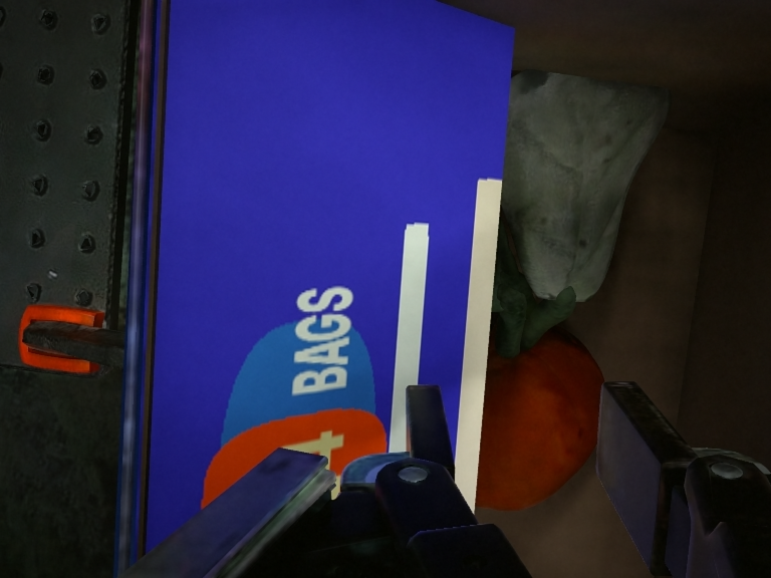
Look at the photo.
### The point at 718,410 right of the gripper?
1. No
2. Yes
2

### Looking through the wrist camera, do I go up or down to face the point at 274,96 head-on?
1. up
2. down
1

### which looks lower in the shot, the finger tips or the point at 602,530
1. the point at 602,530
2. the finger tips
1

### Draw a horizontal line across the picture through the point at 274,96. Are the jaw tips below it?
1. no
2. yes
2

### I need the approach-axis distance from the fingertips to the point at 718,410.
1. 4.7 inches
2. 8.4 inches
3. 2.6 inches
1

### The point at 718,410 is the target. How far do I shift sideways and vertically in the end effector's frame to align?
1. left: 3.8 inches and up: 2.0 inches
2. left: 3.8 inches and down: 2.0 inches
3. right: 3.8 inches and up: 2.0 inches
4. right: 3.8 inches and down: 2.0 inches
4

